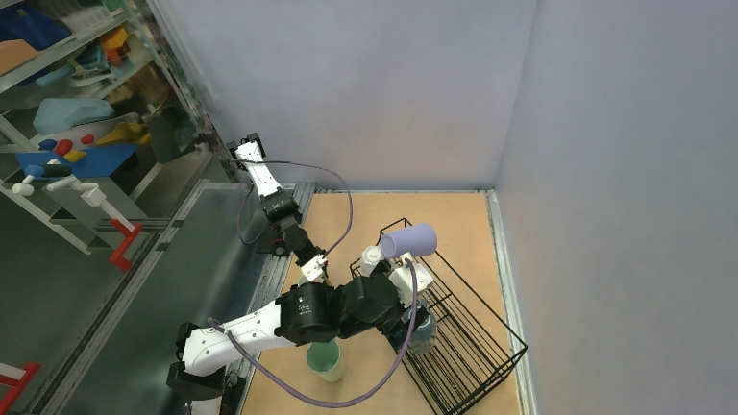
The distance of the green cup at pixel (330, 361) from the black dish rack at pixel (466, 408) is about 373 mm.
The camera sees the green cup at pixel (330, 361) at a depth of 900 mm.
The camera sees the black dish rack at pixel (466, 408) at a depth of 746 mm.
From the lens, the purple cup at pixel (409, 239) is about 770 mm away.
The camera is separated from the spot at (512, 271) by 1030 mm.
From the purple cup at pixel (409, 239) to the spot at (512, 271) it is 466 mm.
